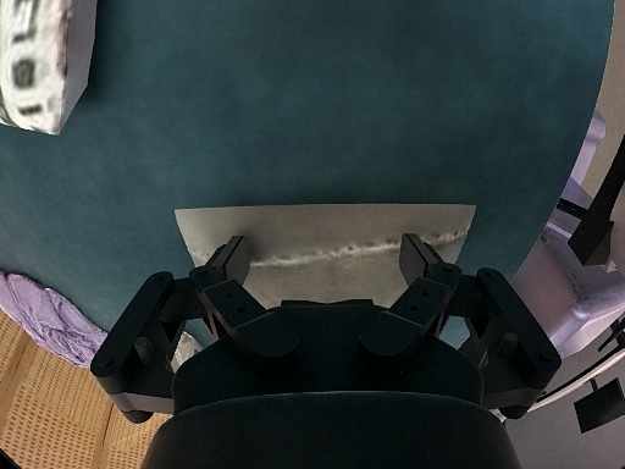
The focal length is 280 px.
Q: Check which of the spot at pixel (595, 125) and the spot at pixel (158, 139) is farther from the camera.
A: the spot at pixel (595, 125)
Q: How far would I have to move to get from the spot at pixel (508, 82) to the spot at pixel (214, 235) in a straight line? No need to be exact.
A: ~17 cm
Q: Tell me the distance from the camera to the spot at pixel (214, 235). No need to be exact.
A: ~15 cm
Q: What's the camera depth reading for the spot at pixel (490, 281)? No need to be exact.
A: ~9 cm
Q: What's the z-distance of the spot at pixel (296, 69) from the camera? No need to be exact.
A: ~10 cm
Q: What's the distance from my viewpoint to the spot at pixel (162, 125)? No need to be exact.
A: ~11 cm
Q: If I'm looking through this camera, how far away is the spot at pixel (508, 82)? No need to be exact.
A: ~9 cm
